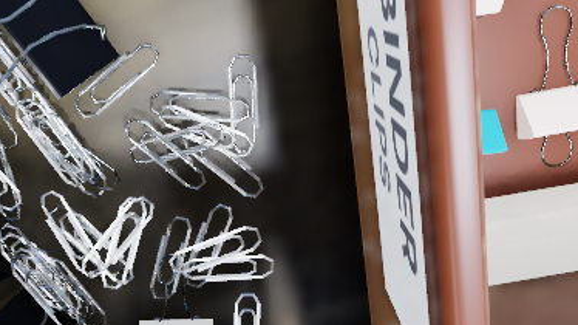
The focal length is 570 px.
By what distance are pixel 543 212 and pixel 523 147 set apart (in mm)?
18

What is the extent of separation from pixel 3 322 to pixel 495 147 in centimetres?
12.9

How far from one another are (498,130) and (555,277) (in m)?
0.04

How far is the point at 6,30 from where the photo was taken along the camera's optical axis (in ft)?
0.39

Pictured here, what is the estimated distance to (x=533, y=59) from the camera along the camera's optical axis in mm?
147

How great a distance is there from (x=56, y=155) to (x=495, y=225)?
0.350ft

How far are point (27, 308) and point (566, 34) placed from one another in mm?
151

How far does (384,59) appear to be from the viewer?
0.09 m

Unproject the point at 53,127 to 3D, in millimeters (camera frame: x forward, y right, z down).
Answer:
(129, -55, -8)

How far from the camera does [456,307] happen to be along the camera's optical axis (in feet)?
0.20

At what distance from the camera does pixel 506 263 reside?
0.14 meters

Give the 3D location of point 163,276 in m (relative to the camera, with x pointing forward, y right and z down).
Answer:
(0.150, -0.034, 0.030)

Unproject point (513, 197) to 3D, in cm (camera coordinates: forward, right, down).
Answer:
(15.4, 5.7, 0.9)

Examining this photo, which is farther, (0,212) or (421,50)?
(0,212)

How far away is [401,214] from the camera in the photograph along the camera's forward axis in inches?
3.71

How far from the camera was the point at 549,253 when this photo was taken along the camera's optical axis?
0.14 m

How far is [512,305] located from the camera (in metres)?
0.13

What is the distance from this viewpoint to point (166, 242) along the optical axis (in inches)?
5.80

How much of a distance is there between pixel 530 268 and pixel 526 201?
0.74 inches
